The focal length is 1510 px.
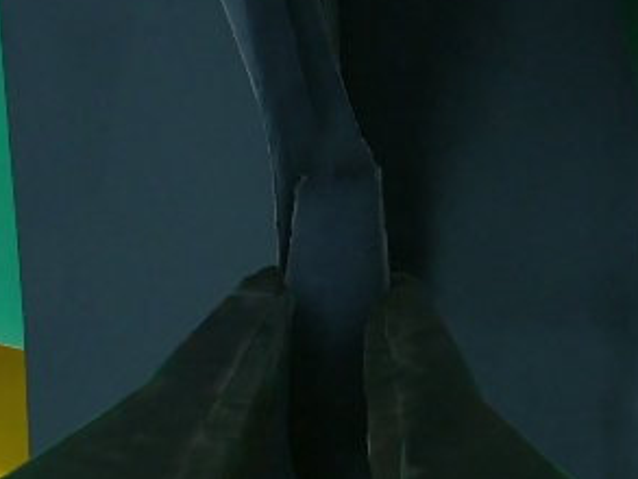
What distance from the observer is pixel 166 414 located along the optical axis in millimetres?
104

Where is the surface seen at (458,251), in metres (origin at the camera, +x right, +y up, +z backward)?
(0.019, -0.002, -0.208)

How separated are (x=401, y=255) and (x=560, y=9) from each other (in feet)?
0.150

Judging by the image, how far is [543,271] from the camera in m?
0.201

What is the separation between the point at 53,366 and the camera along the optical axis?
25.5cm

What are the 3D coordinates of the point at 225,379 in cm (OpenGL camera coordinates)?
(-0.7, -1.0, -11.1)

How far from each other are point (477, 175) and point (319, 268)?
0.230 feet

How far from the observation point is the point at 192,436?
10.0cm

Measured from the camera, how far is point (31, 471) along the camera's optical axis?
0.310 feet

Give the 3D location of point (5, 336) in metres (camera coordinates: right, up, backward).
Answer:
(-0.058, -0.018, -0.286)

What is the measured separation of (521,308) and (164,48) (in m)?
0.064

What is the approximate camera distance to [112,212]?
237mm

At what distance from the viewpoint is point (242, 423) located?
102 mm

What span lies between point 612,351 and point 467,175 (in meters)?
0.031

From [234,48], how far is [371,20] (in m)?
0.021

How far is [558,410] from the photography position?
0.208m

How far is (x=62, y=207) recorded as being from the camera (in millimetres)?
243
